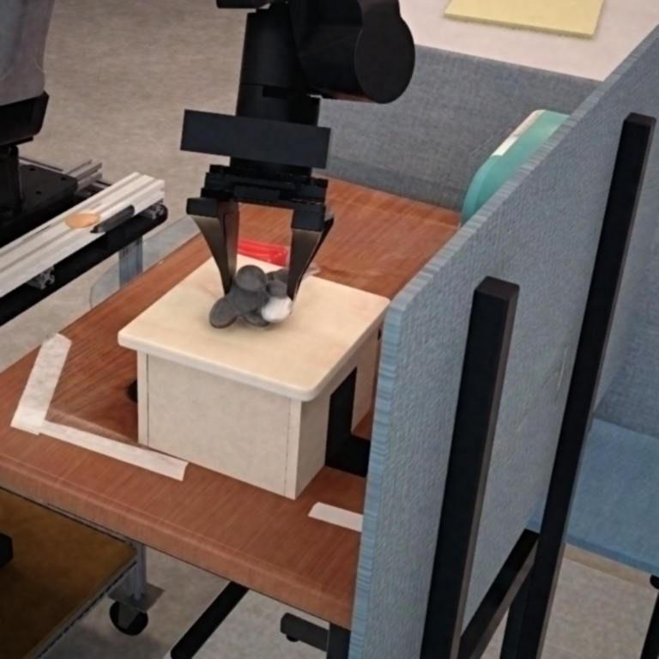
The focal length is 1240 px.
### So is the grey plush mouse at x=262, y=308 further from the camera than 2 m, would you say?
no

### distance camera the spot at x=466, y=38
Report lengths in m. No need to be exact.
About 1.7 m.

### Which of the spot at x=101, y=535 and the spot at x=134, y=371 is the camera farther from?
That's the spot at x=101, y=535.

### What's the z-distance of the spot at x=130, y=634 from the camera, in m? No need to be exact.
Its depth is about 1.7 m.

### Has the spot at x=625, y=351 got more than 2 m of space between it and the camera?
no

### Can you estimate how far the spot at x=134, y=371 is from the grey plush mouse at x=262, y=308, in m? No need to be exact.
I get 0.2 m.

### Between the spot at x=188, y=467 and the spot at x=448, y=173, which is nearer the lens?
That's the spot at x=188, y=467.

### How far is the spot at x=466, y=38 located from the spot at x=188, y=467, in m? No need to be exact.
1.0 m

